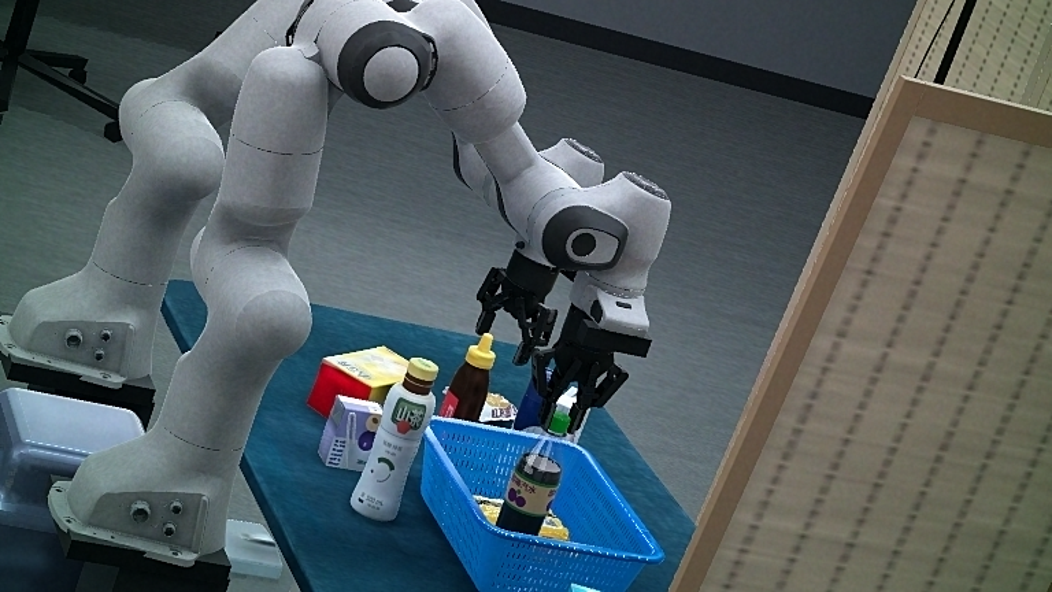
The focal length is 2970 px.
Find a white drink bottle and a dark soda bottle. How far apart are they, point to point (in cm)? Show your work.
White drink bottle: pixel (385, 488), depth ≈ 392.5 cm
Dark soda bottle: pixel (540, 487), depth ≈ 382.3 cm
Offset in the image plane ≈ 20.4 cm
Depth offset = 392.5 - 382.3 = 10.2 cm
Distance = sqrt(offset in the image plane^2 + depth offset^2) = sqrt(20.4^2 + 10.2^2) = 22.8 cm
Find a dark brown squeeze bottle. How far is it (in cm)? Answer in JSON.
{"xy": [462, 387], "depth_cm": 423.5}
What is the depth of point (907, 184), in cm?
290.8
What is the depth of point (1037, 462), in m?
3.107
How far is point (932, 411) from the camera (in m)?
3.031
